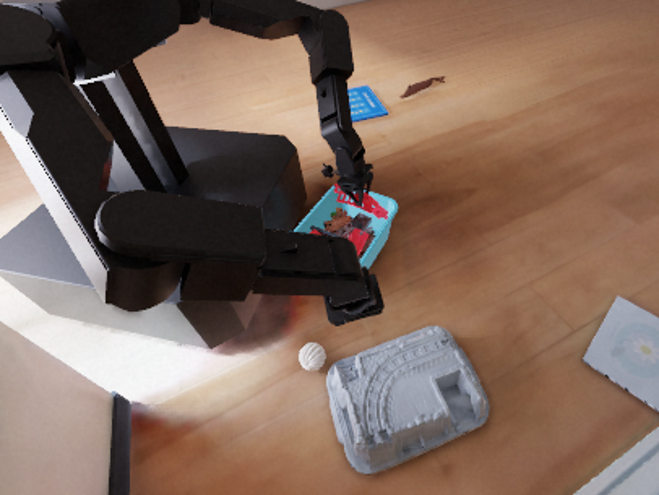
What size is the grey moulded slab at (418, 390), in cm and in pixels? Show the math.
Physical size ≈ 31.2 cm
Edge pixels: (335, 426), (472, 368)
Size in the image = √((472 − 335)² + (426 − 368)²) = 149 px
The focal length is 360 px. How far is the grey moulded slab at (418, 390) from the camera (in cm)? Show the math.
Depth = focal length × physical size / size in the image = 360 × 31.2 / 149 = 75.4 cm
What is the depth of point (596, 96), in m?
1.68
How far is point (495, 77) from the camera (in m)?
1.88
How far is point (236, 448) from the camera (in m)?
0.74
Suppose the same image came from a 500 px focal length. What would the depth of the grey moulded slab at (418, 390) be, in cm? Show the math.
Depth = focal length × physical size / size in the image = 500 × 31.2 / 149 = 104.7 cm
